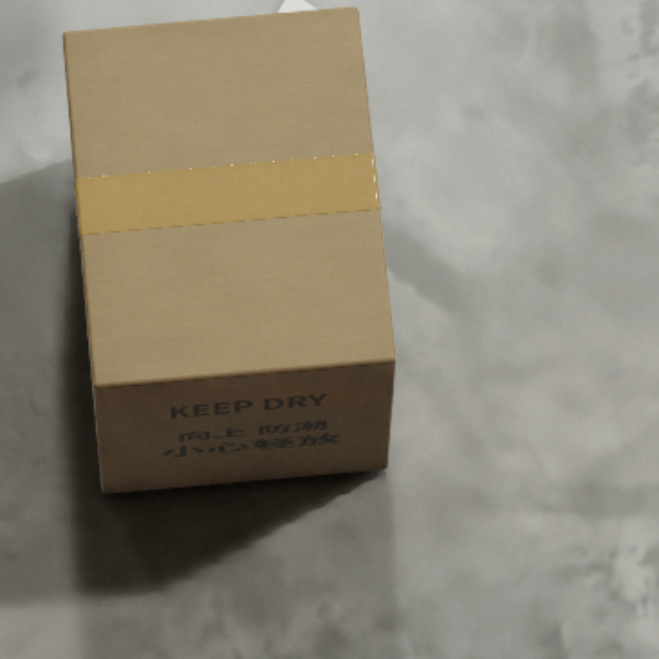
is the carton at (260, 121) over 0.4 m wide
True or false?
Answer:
False.
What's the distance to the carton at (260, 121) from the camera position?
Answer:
4.33 m.
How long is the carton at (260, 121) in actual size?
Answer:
0.39 m.
